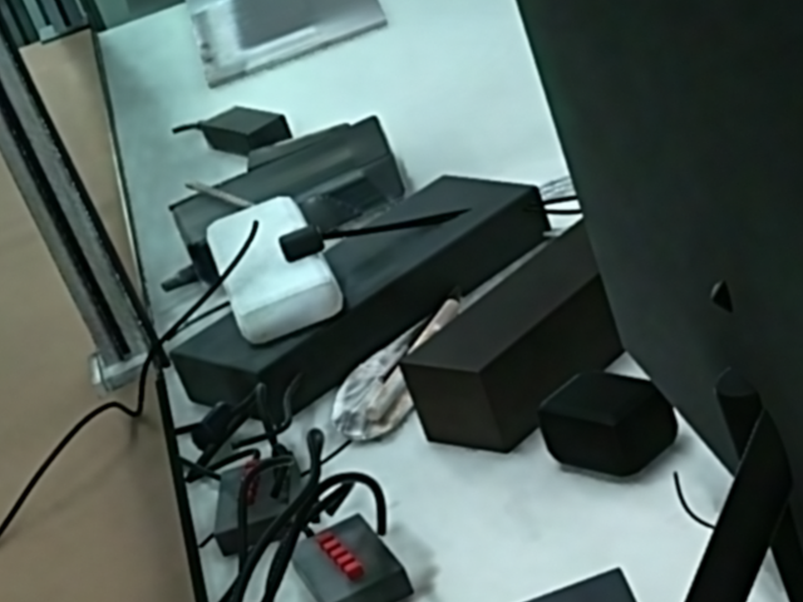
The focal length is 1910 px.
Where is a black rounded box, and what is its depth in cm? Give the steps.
Position in the image: (610, 440)
Edges: (537, 410), (677, 436)
Apparent span = sqrt((677 - 537)^2 + (436 - 410)^2) = 142 px
Actual span ≈ 9.1 cm
Depth = focal length * actual span / apparent span = 1910 * 9.1 / 142 = 122.4 cm
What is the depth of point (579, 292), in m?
1.31
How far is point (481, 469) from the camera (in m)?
1.27
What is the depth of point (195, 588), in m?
1.22
